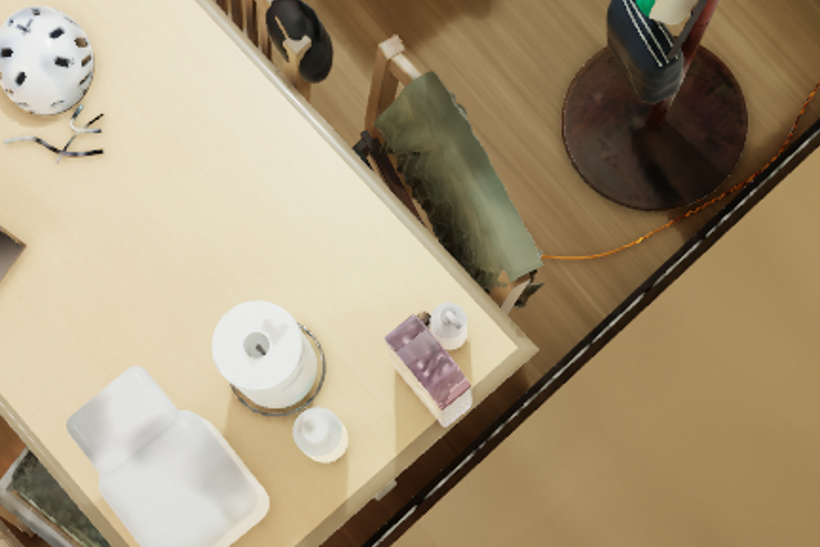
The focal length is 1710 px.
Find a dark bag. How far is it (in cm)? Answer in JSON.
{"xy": [652, 67], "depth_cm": 306.5}
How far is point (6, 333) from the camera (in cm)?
298.3
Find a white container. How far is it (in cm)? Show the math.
Location: (147, 462)
Edge pixels: (112, 510), (216, 427)
Size in pixels = sqrt((216 - 112)^2 + (510 - 427)^2) = 133 px
Real size ≈ 22.4 cm
Distance = focal length * real size / size in pixels = 1710 * 22.4 / 133 = 288.0 cm
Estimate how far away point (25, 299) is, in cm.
298.8
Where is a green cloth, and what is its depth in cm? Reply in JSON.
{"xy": [464, 166], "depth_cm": 280.0}
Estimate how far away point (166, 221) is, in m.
2.974
